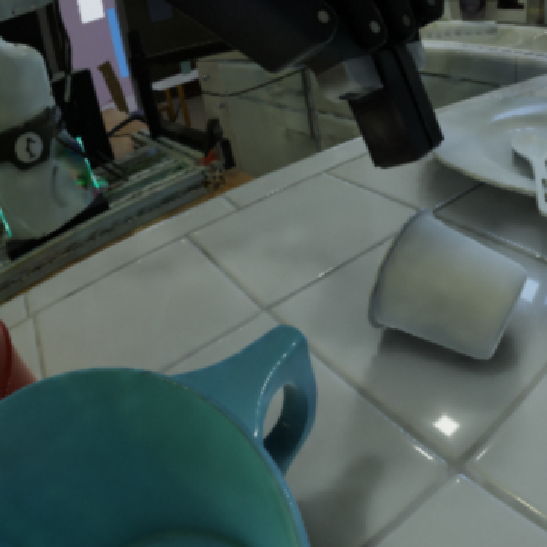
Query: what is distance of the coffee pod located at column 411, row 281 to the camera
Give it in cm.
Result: about 14.1 cm
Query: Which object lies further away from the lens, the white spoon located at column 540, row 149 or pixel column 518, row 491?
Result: the white spoon located at column 540, row 149
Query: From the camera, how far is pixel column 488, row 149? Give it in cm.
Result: about 27.6 cm
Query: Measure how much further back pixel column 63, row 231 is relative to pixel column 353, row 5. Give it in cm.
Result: about 45.3 cm
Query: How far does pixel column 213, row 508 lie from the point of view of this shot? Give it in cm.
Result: about 10.6 cm
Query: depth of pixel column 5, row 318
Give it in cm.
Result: about 25.1 cm
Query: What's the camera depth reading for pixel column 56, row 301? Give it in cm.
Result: about 25.6 cm
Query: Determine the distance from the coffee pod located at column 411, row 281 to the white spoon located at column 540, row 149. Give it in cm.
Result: about 20.2 cm
